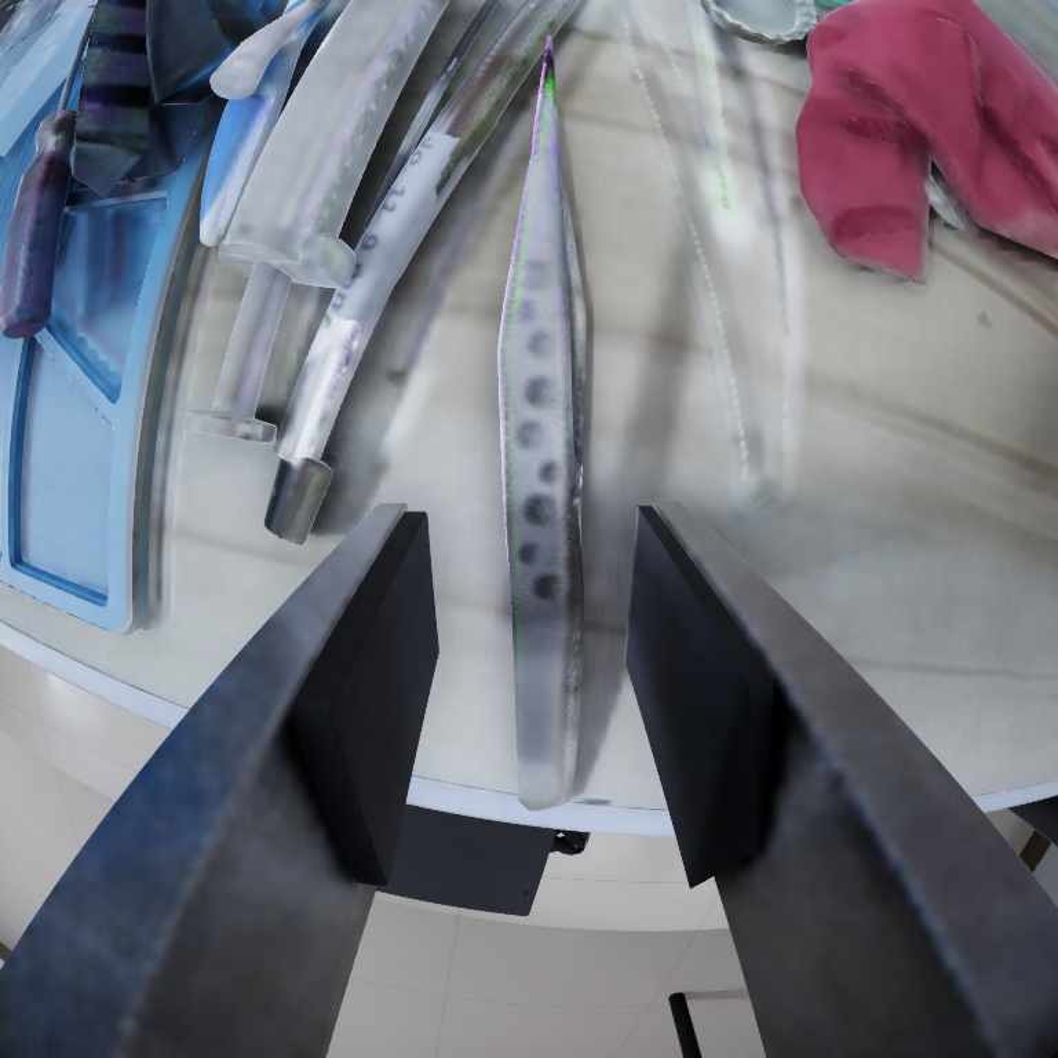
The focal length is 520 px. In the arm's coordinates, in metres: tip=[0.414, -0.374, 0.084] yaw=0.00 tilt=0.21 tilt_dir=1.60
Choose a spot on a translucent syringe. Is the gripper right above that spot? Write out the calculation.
Translucent syringe: at (298, 190)
Going straight down, the gripper lands at: (529, 579)
Error right in the picture ≈ -0.034 m
Error up in the picture ≈ 0.059 m
Picture right, in the arm's axes = (cos(yaw), sin(yaw)) = (cos(0.00), sin(0.00)) = (1.000, 0.000)
Picture up, in the arm's axes = (-sin(yaw), cos(yaw)) = (0.000, 1.000)
Move = error right × picture right + error up × picture up = -0.034 × (1.000, 0.000) + 0.059 × (0.000, 1.000) = (-0.034, 0.059) m
New position = tip + move = (0.414, -0.374) + (-0.034, 0.059) = (0.380, -0.315) m
Distance to move = √((-0.034)² + 0.059²) = 0.068 m
Lined up (within 0.02 m)? 0.068 ≥ 0.02, so no
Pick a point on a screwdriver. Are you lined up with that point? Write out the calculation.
Screwdriver: at (25, 316)
Going straight down, the gripper lands at: (529, 579)
Error right in the picture ≈ -0.099 m
Error up in the picture ≈ 0.051 m
Picture right, in the arm's axes = (cos(yaw), sin(yaw)) = (cos(0.00), sin(0.00)) = (1.000, 0.000)
Picture up, in the arm's axes = (-sin(yaw), cos(yaw)) = (0.000, 1.000)
Move = error right × picture right + error up × picture up = -0.099 × (1.000, 0.000) + 0.051 × (0.000, 1.000) = (-0.099, 0.051) m
New position = tip + move = (0.414, -0.374) + (-0.099, 0.051) = (0.315, -0.323) m
Distance to move = √((-0.099)² + 0.051²) = 0.111 m
Lined up (within 0.02 m)? 0.111 ≥ 0.02, so no
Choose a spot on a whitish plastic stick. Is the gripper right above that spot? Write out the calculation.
Whitish plastic stick: at (233, 86)
Going straight down, the gripper lands at: (529, 579)
Error right in the picture ≈ -0.052 m
Error up in the picture ≈ 0.087 m
Picture right, in the arm's axes = (cos(yaw), sin(yaw)) = (cos(0.00), sin(0.00)) = (1.000, 0.000)
Picture up, in the arm's axes = (-sin(yaw), cos(yaw)) = (0.000, 1.000)
Move = error right × picture right + error up × picture up = -0.052 × (1.000, 0.000) + 0.087 × (0.000, 1.000) = (-0.052, 0.087) m
New position = tip + move = (0.414, -0.374) + (-0.052, 0.087) = (0.362, -0.287) m
Distance to move = √((-0.052)² + 0.087²) = 0.101 m
Lined up (within 0.02 m)? 0.101 ≥ 0.02, so no
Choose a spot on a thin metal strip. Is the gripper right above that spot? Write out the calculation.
Thin metal strip: at (411, 141)
Going straight down, the gripper lands at: (529, 579)
Error right in the picture ≈ -0.021 m
Error up in the picture ≈ 0.076 m
Picture right, in the arm's axes = (cos(yaw), sin(yaw)) = (cos(0.00), sin(0.00)) = (1.000, 0.000)
Picture up, in the arm's axes = (-sin(yaw), cos(yaw)) = (0.000, 1.000)
Move = error right × picture right + error up × picture up = -0.021 × (1.000, 0.000) + 0.076 × (0.000, 1.000) = (-0.021, 0.076) m
New position = tip + move = (0.414, -0.374) + (-0.021, 0.076) = (0.393, -0.298) m
Distance to move = √((-0.021)² + 0.076²) = 0.079 m
Lined up (within 0.02 m)? 0.079 ≥ 0.02, so no
